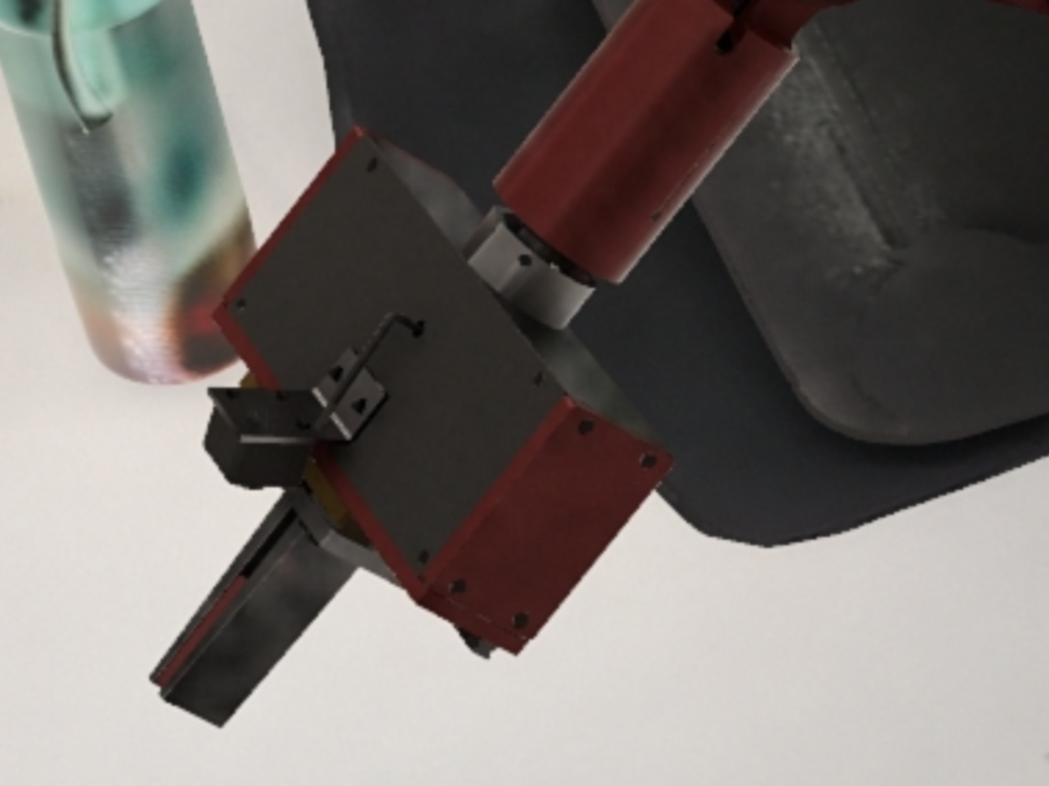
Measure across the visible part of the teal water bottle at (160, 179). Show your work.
Actual size ≈ 7.1 cm
Endpoints: (44, 212), (234, 160)
Apparent size = √((234 − 44)² + (212 − 160)²) = 197 px
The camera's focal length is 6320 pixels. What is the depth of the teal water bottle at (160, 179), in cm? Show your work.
Distance = focal length × actual size / apparent size = 6320 × 7.1 / 197 = 227.8 cm
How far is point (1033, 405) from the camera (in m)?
2.190
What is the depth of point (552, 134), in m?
1.794
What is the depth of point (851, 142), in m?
2.288
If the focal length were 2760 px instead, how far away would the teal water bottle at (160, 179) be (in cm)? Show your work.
Distance = focal length × actual size / apparent size = 2760 × 7.1 / 197 = 99.5 cm
